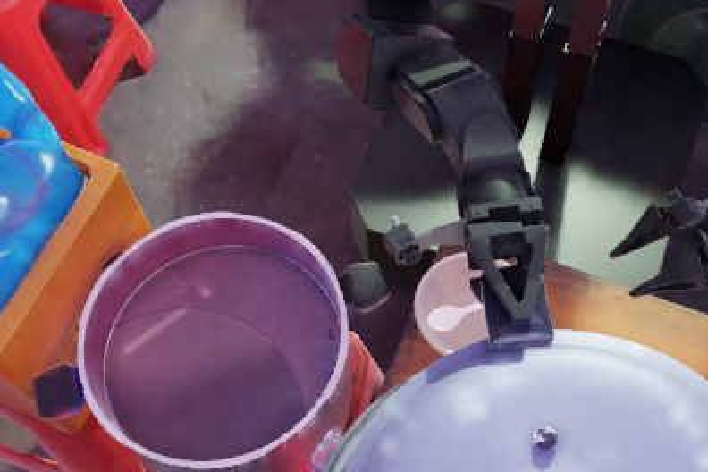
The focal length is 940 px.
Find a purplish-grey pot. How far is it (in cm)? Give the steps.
Position in the image: (195, 378)
Endpoints: (98, 281), (348, 416)
Apparent span = sqrt((348 - 98)^2 + (416 - 281)^2) = 284 px
Actual span: about 38.0 cm
Depth = focal length * actual span / apparent span = 940 * 38.0 / 284 = 125.8 cm
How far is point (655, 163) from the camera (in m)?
1.852
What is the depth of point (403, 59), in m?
1.009
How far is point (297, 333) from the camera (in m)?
1.274
